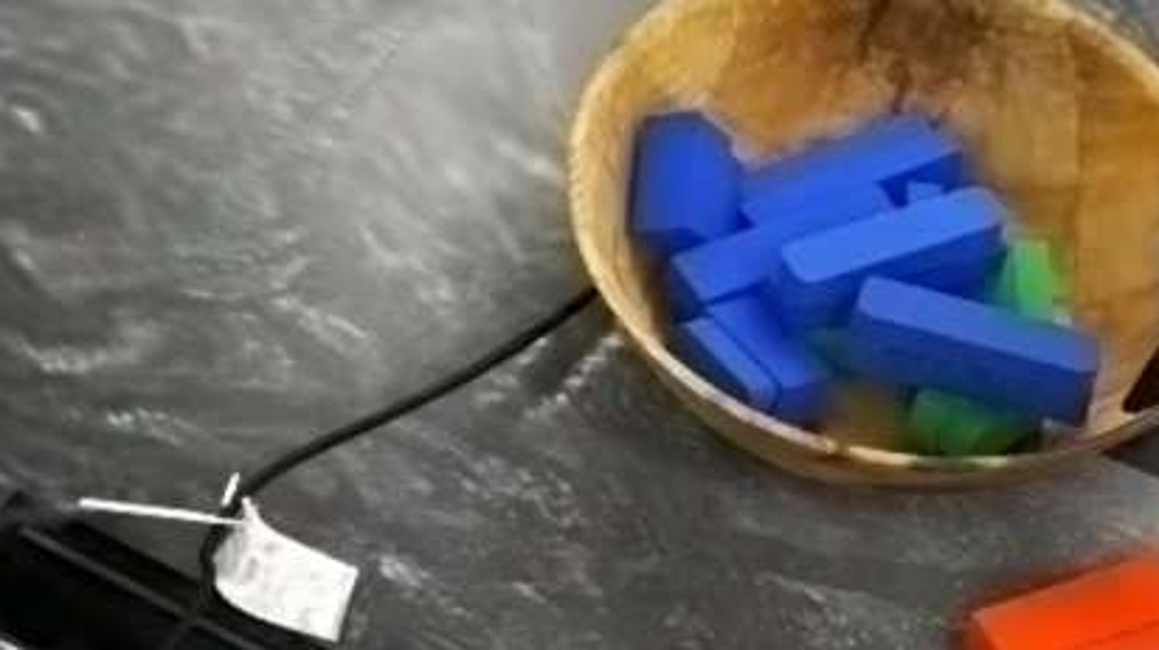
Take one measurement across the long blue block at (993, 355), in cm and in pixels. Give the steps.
Real size: about 12.7 cm
Endpoints: (848, 318), (1094, 382)
Size in pixels = sqrt((1094 - 848)^2 + (382 - 318)^2) = 254 px
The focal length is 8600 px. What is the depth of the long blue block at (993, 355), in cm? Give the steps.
Distance from the camera = focal length * real size / size in pixels = 8600 * 12.7 / 254 = 430.0 cm
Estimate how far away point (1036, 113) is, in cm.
444.6
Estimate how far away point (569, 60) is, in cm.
446.3
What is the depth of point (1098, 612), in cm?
424.0
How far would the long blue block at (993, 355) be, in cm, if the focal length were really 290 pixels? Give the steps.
Distance from the camera = focal length * real size / size in pixels = 290 * 12.7 / 254 = 14.5 cm
